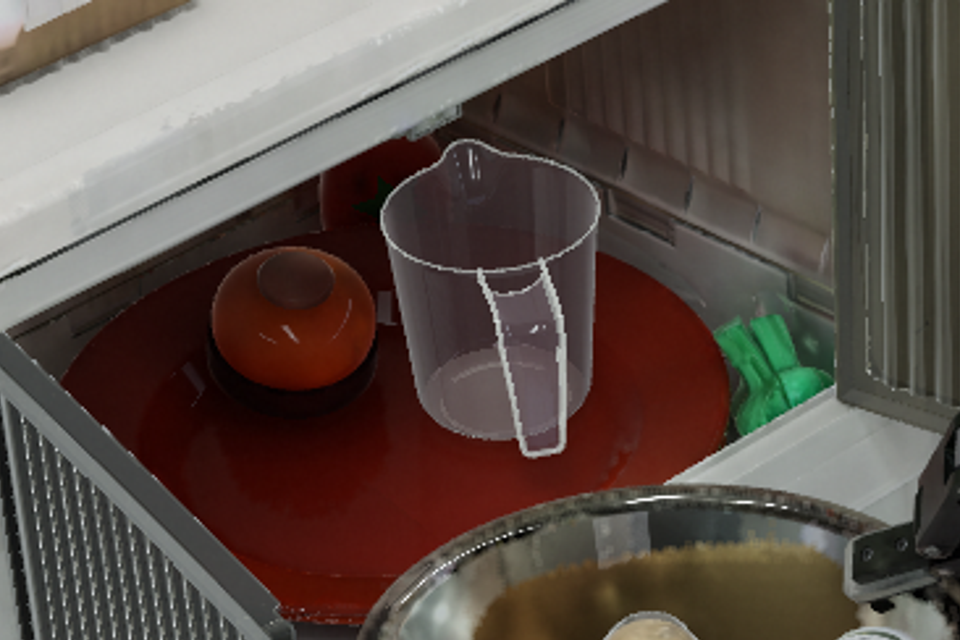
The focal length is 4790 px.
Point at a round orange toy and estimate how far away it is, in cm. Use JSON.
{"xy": [260, 323], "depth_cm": 181.2}
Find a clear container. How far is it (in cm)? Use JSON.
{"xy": [476, 358], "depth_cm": 178.6}
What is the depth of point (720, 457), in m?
1.746
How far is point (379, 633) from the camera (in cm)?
152.5
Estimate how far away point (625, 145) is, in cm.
187.4
